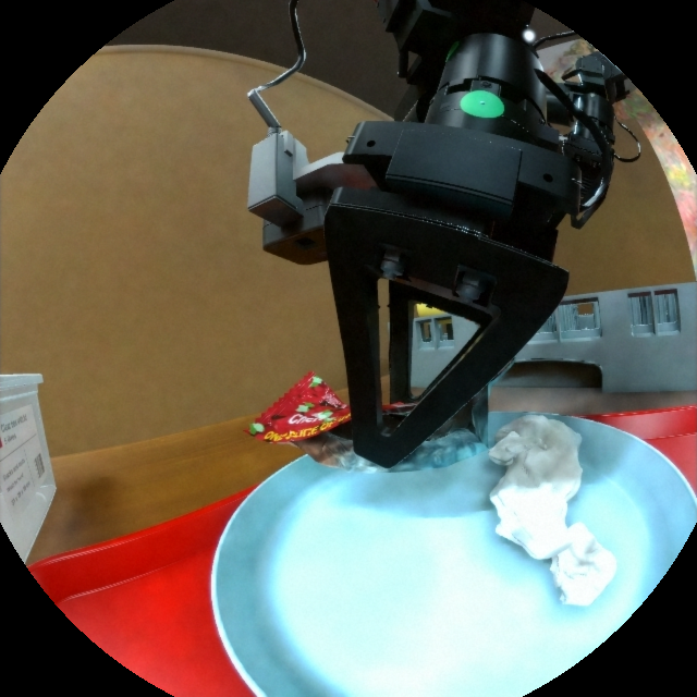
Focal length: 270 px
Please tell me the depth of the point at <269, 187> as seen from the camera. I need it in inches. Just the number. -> 3.6
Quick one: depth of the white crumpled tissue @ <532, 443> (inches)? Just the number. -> 4.2
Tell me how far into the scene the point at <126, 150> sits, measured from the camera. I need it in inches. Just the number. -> 9.1
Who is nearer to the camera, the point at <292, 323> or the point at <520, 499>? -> point at <520, 499>
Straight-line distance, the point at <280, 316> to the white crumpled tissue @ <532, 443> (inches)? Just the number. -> 14.5
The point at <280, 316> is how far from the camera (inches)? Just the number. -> 15.9
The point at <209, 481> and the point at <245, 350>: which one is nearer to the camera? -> point at <209, 481>
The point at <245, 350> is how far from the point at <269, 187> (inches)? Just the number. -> 12.0
